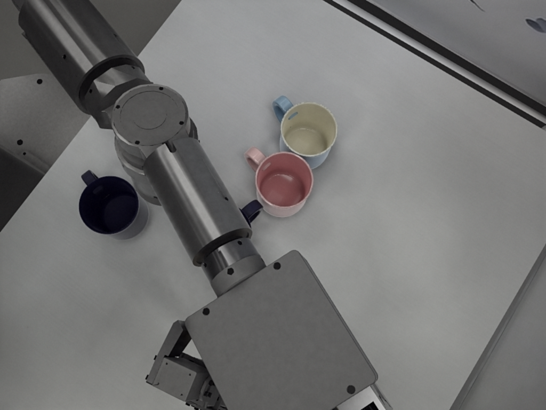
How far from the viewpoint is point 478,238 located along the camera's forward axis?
854mm

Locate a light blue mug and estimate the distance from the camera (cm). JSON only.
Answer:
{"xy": [301, 134], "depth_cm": 87.1}

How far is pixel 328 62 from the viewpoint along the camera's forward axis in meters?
0.901

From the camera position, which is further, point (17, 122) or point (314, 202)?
point (17, 122)

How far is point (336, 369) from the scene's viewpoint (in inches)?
13.99

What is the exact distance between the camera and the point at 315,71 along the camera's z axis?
89.8cm

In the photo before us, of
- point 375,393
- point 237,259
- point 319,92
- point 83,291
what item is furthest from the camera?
point 319,92

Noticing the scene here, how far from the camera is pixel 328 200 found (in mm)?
859

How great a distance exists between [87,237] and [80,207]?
10.0cm

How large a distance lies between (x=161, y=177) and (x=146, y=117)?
0.063 metres

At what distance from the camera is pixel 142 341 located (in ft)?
2.668

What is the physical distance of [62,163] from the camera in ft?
2.817

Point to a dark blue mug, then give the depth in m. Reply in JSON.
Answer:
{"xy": [106, 212], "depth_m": 0.840}

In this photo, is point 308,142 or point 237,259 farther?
point 308,142

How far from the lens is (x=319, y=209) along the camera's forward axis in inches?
33.71

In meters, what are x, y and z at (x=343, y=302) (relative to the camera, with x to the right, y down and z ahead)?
(0.105, 0.146, 0.831)

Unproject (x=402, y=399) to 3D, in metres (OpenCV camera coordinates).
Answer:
(0.190, 0.283, 0.808)

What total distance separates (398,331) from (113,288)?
43.0 cm

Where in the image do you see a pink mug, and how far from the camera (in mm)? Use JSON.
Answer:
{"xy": [278, 188], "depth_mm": 854}

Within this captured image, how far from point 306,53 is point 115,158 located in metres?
0.349
